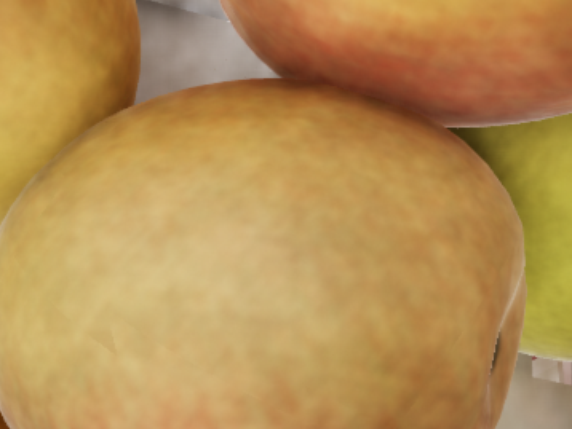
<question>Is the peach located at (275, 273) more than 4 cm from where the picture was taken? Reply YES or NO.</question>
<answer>YES</answer>
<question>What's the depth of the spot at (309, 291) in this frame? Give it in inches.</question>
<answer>3.4 in</answer>
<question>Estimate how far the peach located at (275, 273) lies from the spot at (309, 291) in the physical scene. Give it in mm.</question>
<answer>3 mm</answer>
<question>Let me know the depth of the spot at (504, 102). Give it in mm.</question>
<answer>98 mm</answer>
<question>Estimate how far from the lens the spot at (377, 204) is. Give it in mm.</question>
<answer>90 mm</answer>
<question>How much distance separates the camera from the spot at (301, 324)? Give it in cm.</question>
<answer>8.6 cm</answer>
